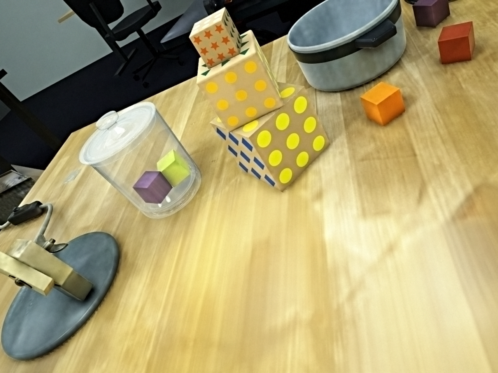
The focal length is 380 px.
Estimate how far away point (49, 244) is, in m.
0.35
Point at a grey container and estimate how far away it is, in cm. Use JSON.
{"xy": [323, 44], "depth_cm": 38.3}
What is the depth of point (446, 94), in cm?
34.0
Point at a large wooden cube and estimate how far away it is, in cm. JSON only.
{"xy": [281, 137], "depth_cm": 33.1}
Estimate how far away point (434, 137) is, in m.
0.31
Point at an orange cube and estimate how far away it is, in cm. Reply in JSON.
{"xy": [379, 99], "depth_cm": 33.7}
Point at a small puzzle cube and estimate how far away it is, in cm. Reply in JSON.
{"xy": [207, 35], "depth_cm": 28.9}
